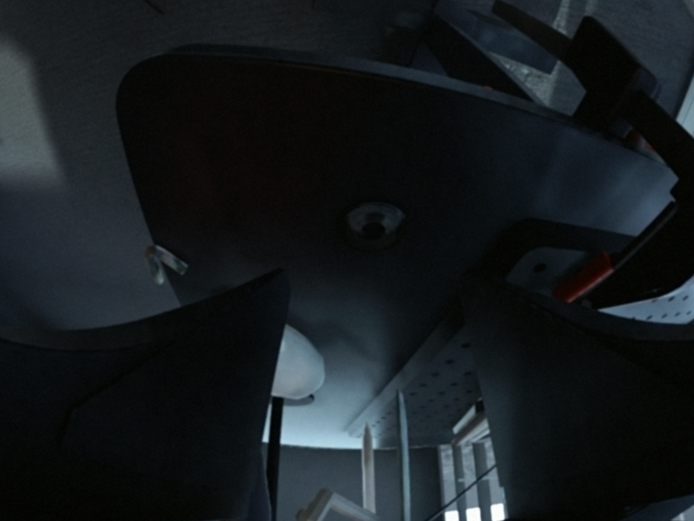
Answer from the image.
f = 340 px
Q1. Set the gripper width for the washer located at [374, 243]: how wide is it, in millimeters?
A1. 25

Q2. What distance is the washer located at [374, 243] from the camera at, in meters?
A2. 0.127

